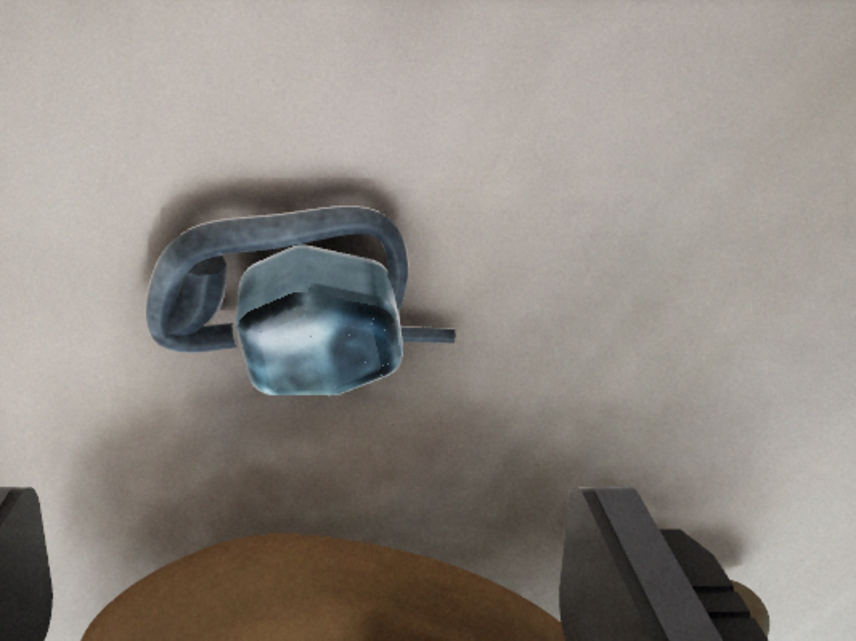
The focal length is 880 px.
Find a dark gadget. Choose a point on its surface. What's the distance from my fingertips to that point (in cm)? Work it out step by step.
Where the fingertips would meet: at (304, 548), depth ≈ 11.3 cm
Dark gadget: at (325, 298), depth ≈ 17.7 cm
Ahead = object depth − fingertip depth = 17.7 − 11.3 = 6.4 cm
Right of the fingertips ≈ 0.1 cm
Down from the fingertips ≈ -3.4 cm
Distance = √(ahead² + right² + down²) = √(6.4² + 0.1² + (-3.4)²) = 7.2 cm
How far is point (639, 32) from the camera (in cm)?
16.1
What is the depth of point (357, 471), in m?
0.243
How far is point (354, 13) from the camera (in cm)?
15.9
